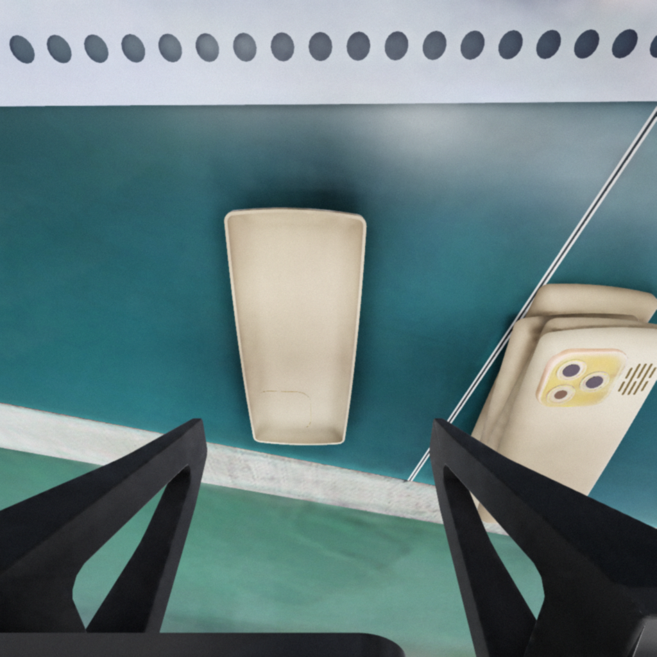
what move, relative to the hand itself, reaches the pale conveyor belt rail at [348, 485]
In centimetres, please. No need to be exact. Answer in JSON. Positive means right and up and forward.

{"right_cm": 2, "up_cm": -12, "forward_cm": 10}

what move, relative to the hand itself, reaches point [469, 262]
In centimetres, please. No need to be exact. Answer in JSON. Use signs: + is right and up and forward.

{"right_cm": 6, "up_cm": 4, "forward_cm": 7}

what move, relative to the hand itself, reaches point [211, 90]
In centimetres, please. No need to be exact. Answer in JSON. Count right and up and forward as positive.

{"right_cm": -4, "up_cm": 10, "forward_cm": 5}

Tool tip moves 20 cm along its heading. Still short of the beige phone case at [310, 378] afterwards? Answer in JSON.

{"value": false}

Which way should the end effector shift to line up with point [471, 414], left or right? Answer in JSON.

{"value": "right"}

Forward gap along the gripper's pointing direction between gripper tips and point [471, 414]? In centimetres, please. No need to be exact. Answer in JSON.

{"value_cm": 8}

